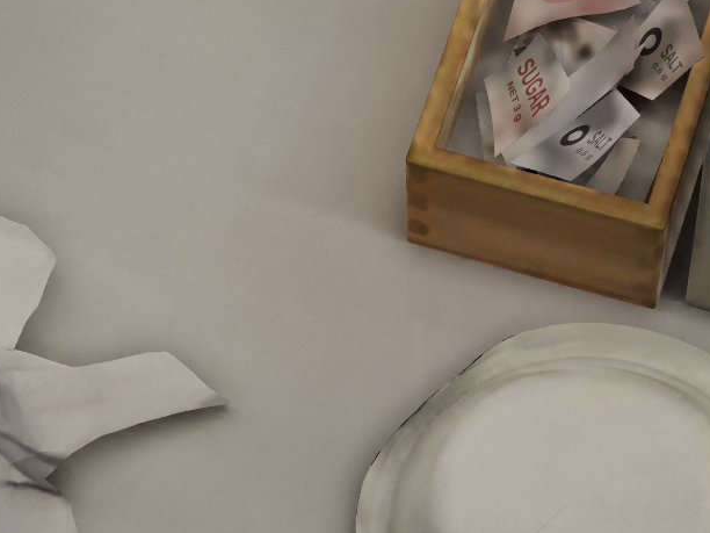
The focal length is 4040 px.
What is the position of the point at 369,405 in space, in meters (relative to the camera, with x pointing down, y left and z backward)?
(0.047, -0.005, -1.368)

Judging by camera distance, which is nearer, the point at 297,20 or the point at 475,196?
the point at 475,196

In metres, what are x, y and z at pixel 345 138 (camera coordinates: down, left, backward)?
(-0.045, 0.003, -1.414)

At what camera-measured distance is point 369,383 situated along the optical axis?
54.01 inches

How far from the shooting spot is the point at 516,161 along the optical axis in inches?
52.89

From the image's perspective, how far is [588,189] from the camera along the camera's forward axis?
4.378ft

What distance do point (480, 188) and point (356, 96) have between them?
96mm

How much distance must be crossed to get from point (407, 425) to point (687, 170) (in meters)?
0.127

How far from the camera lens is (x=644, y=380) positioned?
4.368 feet

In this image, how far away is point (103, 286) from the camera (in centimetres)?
139.0

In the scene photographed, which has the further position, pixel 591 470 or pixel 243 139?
pixel 243 139

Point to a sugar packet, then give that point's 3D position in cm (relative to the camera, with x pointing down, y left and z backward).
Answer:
(512, 89), at (-5.9, -5.3, -135.6)

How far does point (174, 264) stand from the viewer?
1393mm

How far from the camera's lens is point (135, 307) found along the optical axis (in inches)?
54.56

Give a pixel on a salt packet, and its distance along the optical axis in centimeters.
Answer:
(682, 50), 135.7 centimeters

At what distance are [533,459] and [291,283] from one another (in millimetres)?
121

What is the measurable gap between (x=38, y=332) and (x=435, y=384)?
137 millimetres

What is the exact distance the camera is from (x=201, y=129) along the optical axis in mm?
1416
